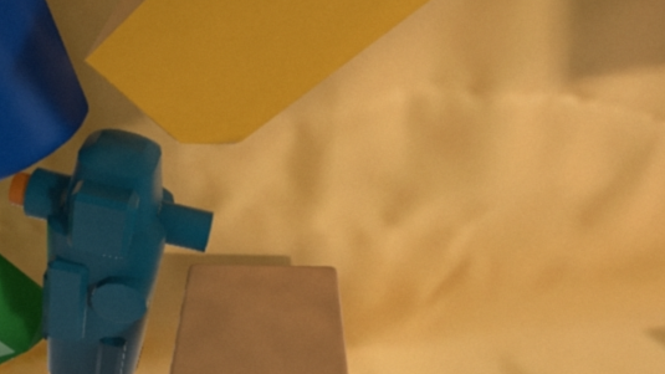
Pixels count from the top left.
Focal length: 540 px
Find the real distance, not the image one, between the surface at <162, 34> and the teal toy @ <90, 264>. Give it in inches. 1.9 inches
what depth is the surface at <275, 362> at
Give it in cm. 8.9 centimetres
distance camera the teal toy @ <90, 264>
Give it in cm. 8.8 centimetres
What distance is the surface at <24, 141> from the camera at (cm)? 8.0 centimetres
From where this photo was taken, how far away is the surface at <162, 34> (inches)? 2.3 inches
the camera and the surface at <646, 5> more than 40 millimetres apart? yes
